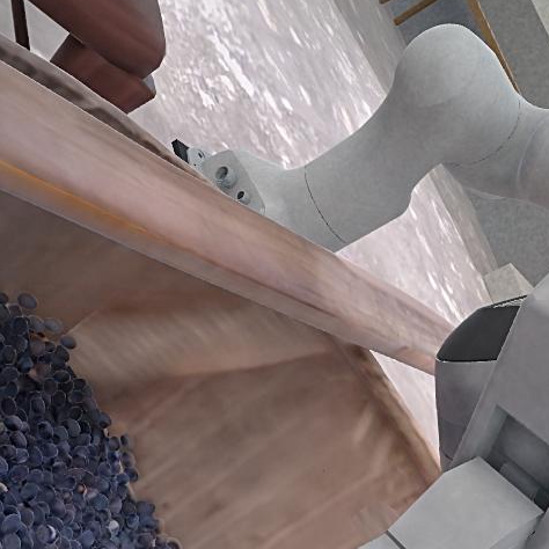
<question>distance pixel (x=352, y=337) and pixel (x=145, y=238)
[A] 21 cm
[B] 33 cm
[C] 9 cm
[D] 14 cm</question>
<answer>[A] 21 cm</answer>
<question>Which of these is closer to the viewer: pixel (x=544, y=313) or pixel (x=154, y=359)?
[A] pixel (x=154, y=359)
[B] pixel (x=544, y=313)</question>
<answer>[B] pixel (x=544, y=313)</answer>
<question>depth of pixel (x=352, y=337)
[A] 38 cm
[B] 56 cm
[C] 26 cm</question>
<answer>[B] 56 cm</answer>
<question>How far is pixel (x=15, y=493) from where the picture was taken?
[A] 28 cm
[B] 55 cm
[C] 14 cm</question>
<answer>[B] 55 cm</answer>
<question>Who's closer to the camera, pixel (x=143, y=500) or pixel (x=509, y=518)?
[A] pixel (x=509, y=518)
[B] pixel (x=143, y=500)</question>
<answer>[A] pixel (x=509, y=518)</answer>
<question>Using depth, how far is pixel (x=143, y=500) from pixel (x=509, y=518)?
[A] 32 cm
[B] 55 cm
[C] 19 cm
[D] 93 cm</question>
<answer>[B] 55 cm</answer>
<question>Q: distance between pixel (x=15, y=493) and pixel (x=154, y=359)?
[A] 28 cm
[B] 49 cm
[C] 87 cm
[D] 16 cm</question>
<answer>[D] 16 cm</answer>
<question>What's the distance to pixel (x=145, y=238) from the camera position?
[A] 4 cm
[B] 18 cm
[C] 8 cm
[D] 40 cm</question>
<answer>[D] 40 cm</answer>
